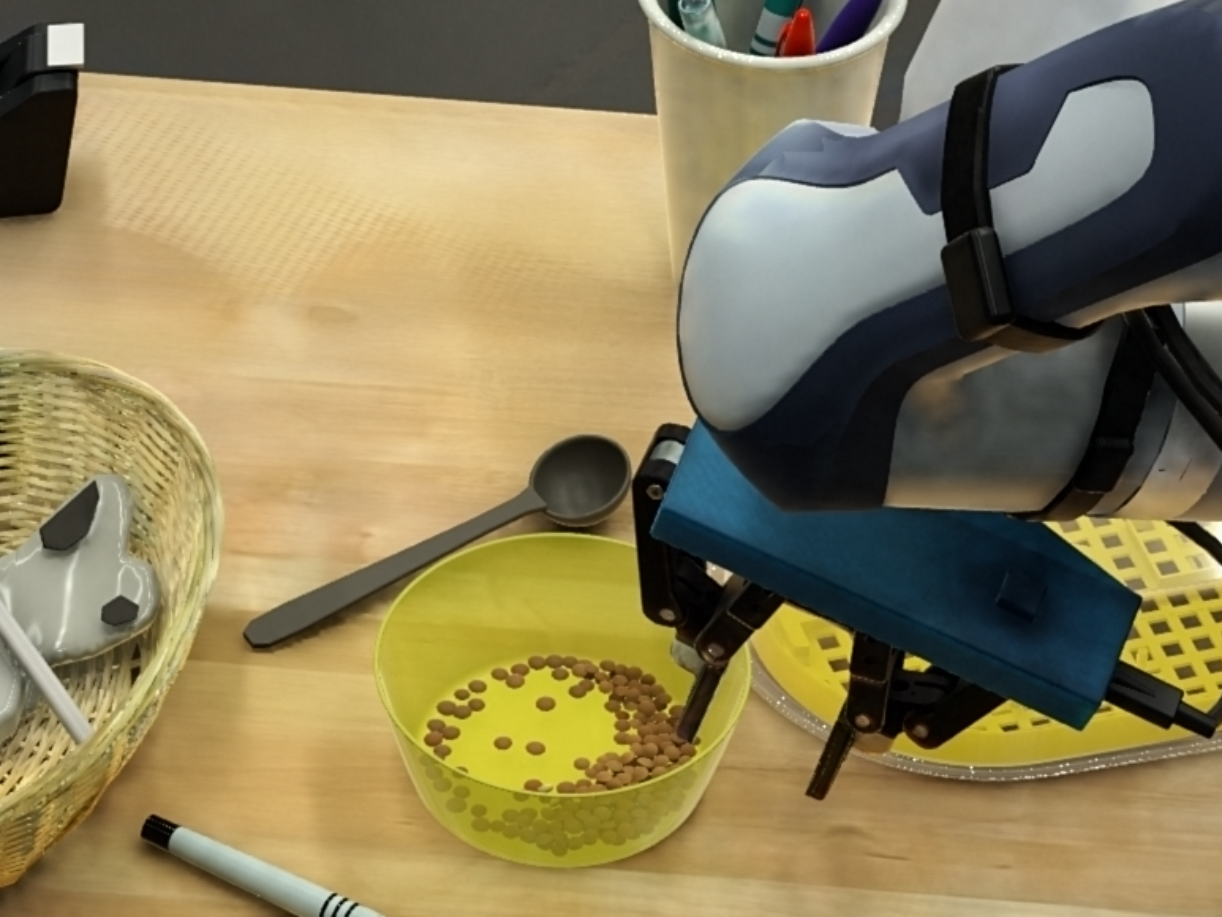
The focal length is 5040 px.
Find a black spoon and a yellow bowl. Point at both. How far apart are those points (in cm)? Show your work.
Black spoon: at (596, 470), depth ~ 172.1 cm
Yellow bowl: at (486, 612), depth ~ 164.7 cm
Gap in the image plane ~ 5.9 cm
Depth gap = 172.1 - 164.7 = 7.4 cm
Total distance = sqrt(gap in the image plane**2 + depth gap**2) = sqrt(5.9**2 + 7.4**2) = 9.5 cm
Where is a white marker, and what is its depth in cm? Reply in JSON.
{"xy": [313, 901], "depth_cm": 156.5}
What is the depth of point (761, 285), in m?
1.273
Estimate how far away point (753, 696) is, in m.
1.652
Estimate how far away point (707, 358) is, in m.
1.292
